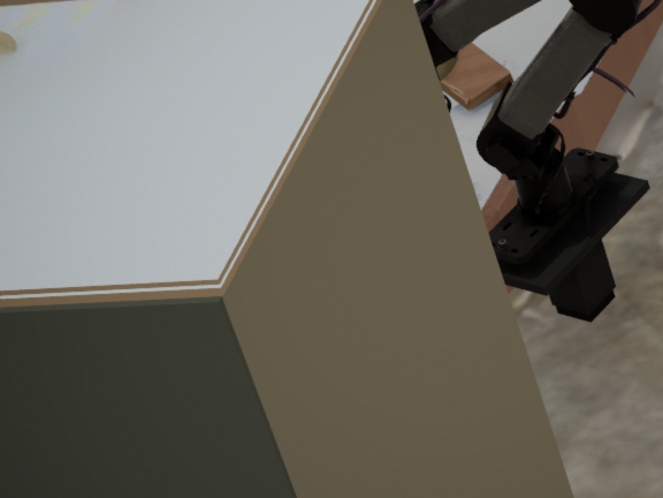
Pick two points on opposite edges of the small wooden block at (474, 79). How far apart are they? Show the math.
Real size: about 7.3 cm
Edge pixels: (457, 102), (492, 58)
Apparent size = sqrt((492 - 457)^2 + (102 - 58)^2) = 56 px
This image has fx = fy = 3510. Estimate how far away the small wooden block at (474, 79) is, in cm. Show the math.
Depth = focal length * real size / apparent size = 3510 * 7.3 / 56 = 457.6 cm
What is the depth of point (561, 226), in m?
4.06
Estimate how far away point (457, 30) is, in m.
3.93
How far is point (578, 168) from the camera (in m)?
4.13
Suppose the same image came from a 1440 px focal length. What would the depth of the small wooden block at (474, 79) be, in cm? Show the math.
Depth = focal length * real size / apparent size = 1440 * 7.3 / 56 = 187.7 cm
